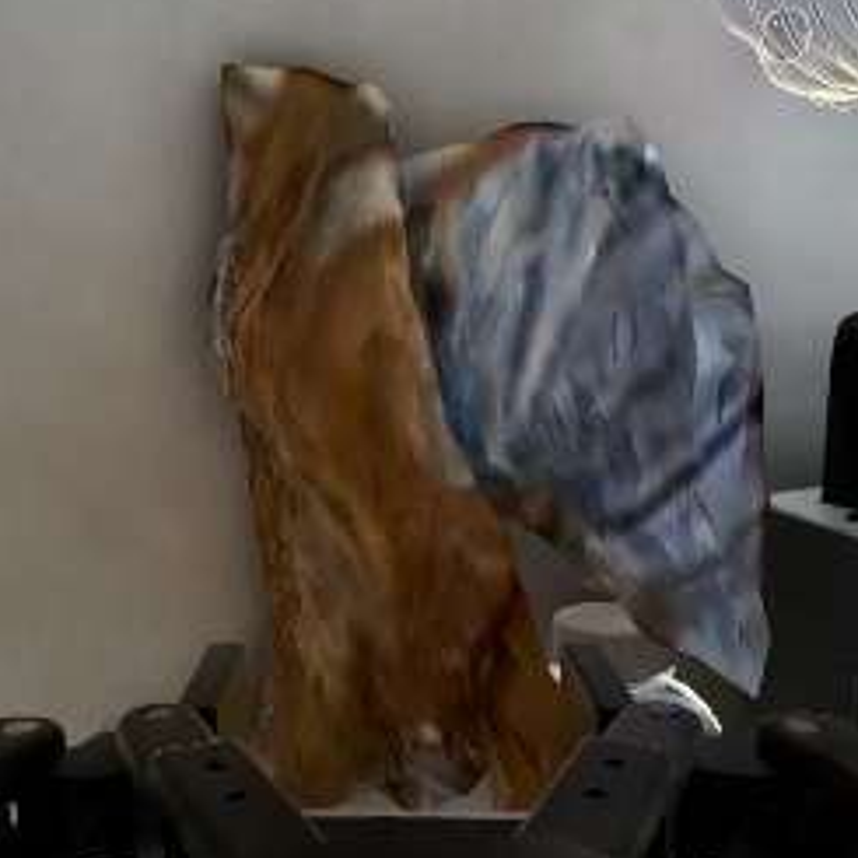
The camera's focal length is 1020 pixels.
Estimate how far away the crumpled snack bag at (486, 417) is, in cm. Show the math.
Physical size: about 12.7 cm
Opposite edges: (486, 137), (486, 773)
Size in the image = 773 - 137 = 636 px
Depth = focal length * physical size / size in the image = 1020 * 12.7 / 636 = 20.4 cm
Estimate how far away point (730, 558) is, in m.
0.199
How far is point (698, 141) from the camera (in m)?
0.236
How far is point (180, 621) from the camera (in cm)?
23.7
